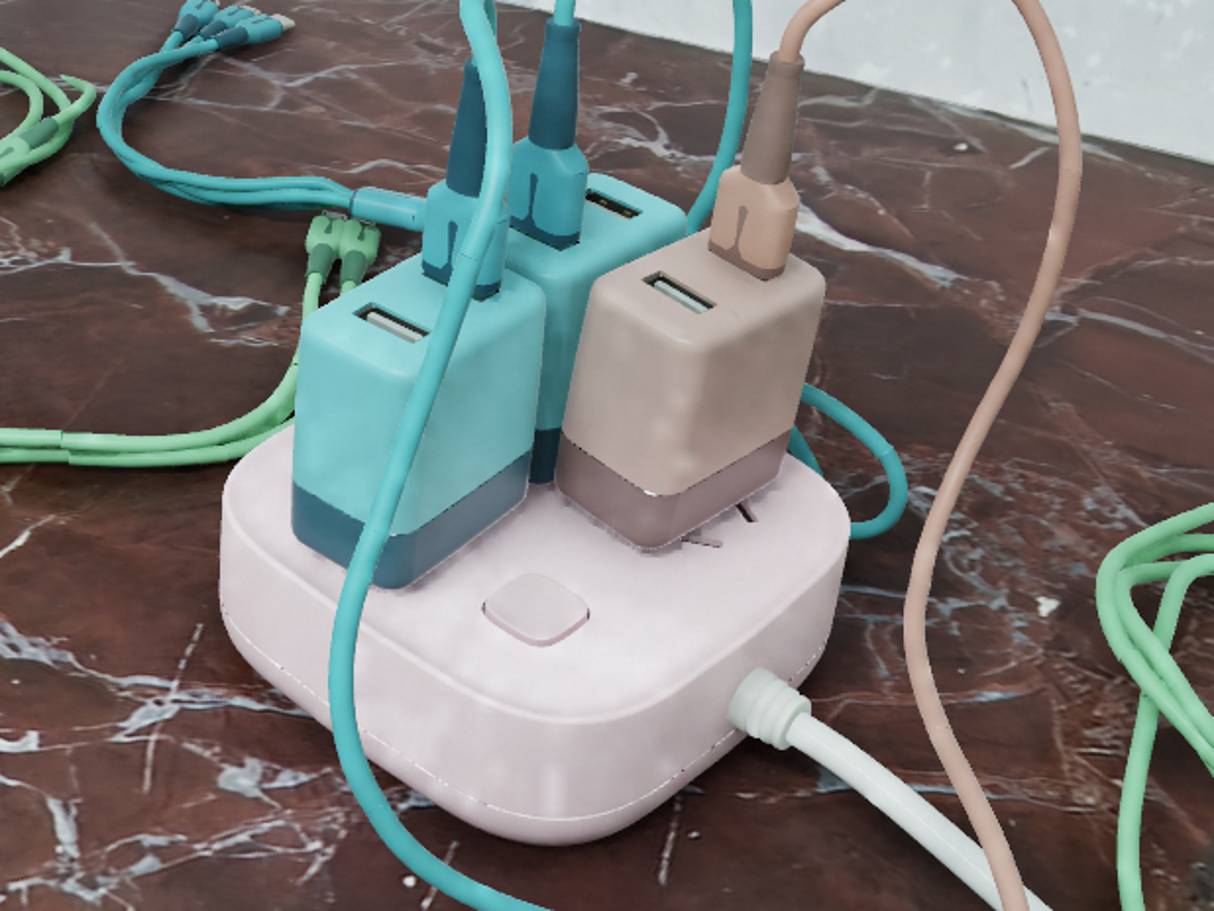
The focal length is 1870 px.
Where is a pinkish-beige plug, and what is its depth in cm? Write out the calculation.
Location: (716, 419)
Opposite edges: (603, 274), (816, 323)
Apparent size = sqrt((816 - 603)^2 + (323 - 274)^2) = 219 px
Actual size ≈ 4.0 cm
Depth = focal length * actual size / apparent size = 1870 * 4.0 / 219 = 34.2 cm
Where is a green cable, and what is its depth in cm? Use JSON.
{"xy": [1136, 562], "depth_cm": 36.0}
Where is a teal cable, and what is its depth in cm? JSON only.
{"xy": [256, 30], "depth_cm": 57.9}
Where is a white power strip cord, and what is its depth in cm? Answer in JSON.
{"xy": [875, 784], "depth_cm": 30.6}
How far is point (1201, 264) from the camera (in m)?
0.507
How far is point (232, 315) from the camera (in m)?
0.449
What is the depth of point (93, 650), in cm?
34.6
